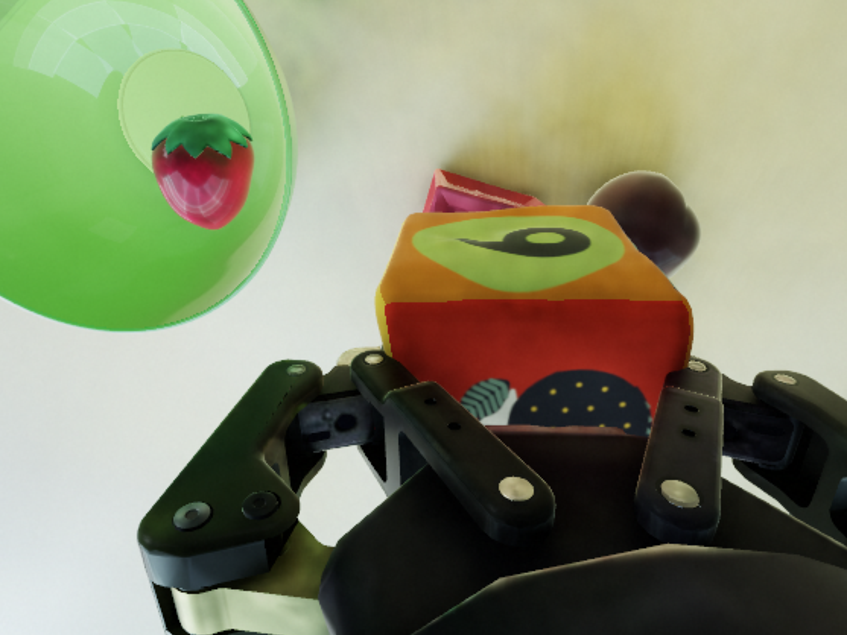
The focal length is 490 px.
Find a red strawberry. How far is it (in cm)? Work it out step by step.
Position in the image: (210, 154)
Edges: (203, 113), (203, 227)
Apparent size = 227 − 113 = 114 px
Actual size ≈ 5.0 cm
Distance = focal length × actual size / apparent size = 490 × 5.0 / 114 = 21.5 cm
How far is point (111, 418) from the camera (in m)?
0.315
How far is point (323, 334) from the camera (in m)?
0.287
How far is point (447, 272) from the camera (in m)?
0.124
